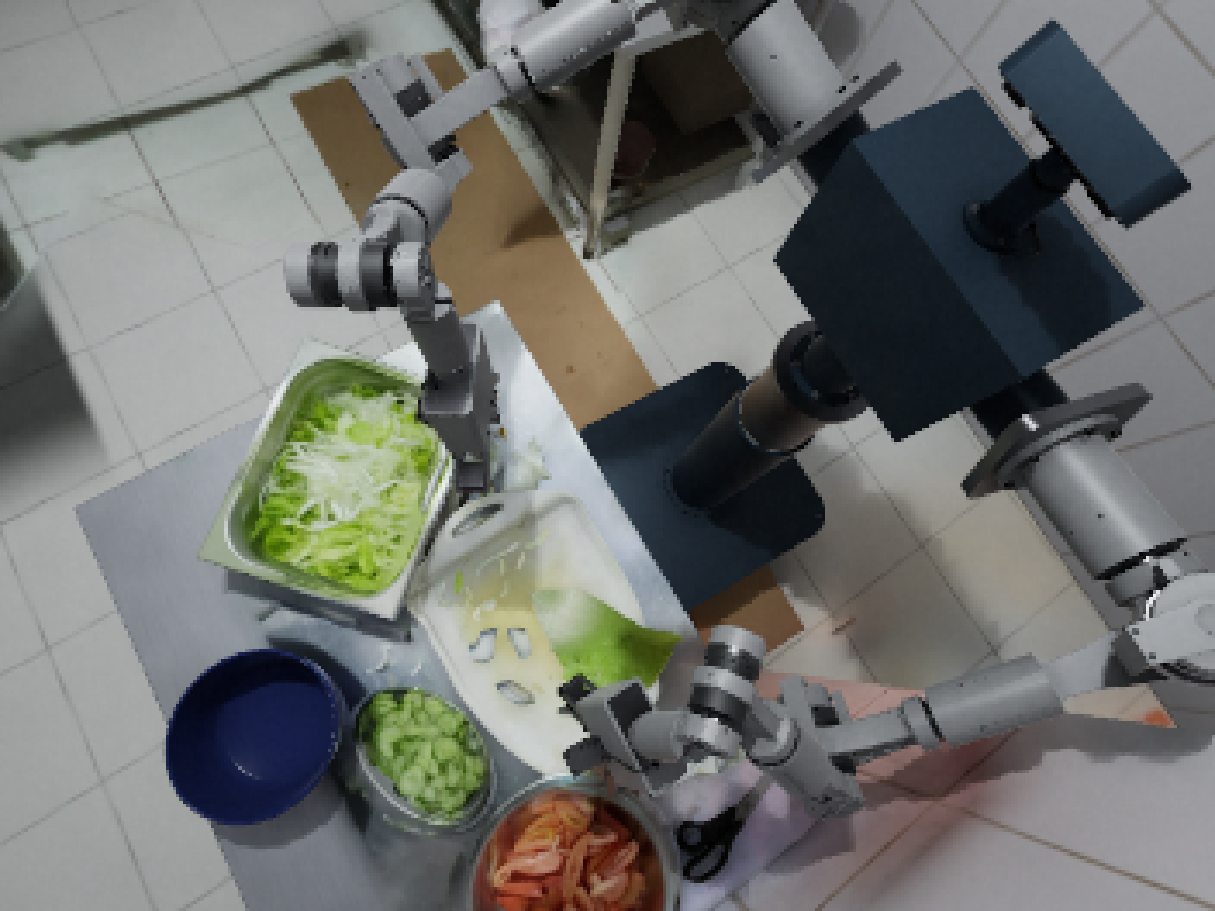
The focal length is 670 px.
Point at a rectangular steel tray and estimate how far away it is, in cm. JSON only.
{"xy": [329, 370], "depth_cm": 95.1}
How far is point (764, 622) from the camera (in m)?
1.88
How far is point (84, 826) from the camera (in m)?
1.56
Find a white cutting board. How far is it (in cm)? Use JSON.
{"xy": [602, 574], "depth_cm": 98.5}
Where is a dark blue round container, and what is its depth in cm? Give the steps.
Location: (219, 740)
Edges: (196, 679), (310, 793)
Apparent span = sqrt((310 - 196)**2 + (793 - 679)**2) = 161 px
Real span ~ 19.5 cm
Distance from the camera = focal length * real span / apparent span = 670 * 19.5 / 161 = 81.1 cm
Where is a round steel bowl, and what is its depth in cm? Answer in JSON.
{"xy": [498, 829], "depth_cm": 84.1}
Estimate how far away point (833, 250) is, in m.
0.73
